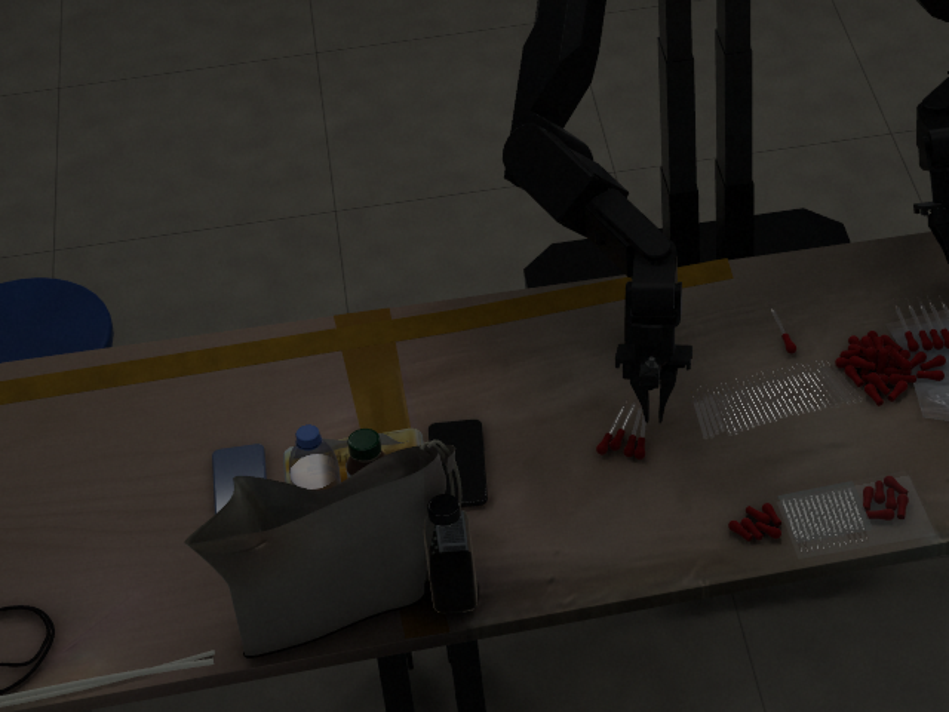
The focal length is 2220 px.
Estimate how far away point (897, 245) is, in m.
3.345
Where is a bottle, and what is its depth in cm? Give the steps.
Pixel: (448, 546)
Edges: (427, 565), (474, 559)
Apparent span = √((474 − 427)² + (565 − 559)²) = 47 px
Real span ≈ 6.1 cm
Depth = focal length × real span / apparent span = 2220 × 6.1 / 47 = 288.1 cm
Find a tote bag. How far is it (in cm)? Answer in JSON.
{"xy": [359, 551], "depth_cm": 279.7}
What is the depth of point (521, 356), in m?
3.230
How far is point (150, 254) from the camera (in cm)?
465.8
